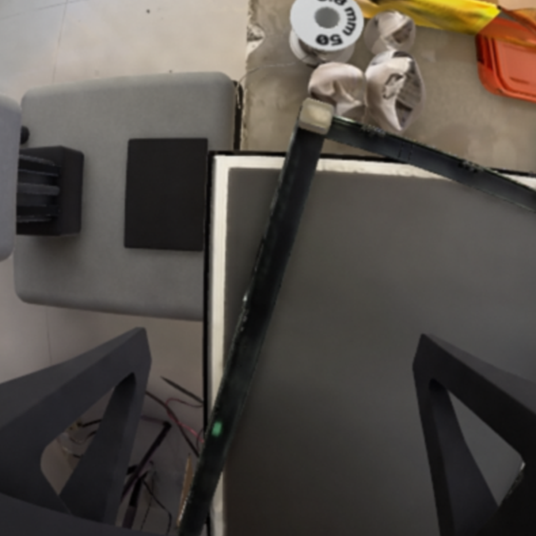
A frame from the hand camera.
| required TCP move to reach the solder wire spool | right: 25 millimetres, up: 103 millimetres and forward: 203 millimetres |
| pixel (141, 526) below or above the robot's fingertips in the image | below |
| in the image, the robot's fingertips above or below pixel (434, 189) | below |
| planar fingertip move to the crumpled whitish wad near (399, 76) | right: 84 millimetres and up: 81 millimetres |
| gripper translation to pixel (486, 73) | right: 182 millimetres, up: 95 millimetres and forward: 240 millimetres |
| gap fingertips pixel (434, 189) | 187 millimetres |
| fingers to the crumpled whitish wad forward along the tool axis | 191 millimetres |
